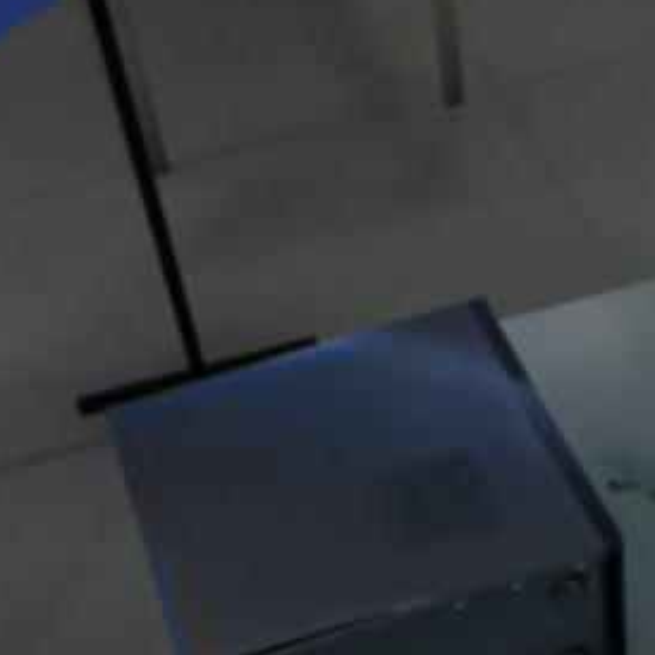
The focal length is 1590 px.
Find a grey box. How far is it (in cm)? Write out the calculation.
Pixel: (345, 553)
Edges: (163, 605), (580, 465)
Size in pixels = √((580 - 163)² + (605 - 465)²) = 440 px
Actual size ≈ 36.8 cm
Depth = focal length · actual size / size in pixels = 1590 · 36.8 / 440 = 133.0 cm
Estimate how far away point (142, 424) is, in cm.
144.4
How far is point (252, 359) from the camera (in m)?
2.88
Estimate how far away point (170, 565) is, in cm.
131.7
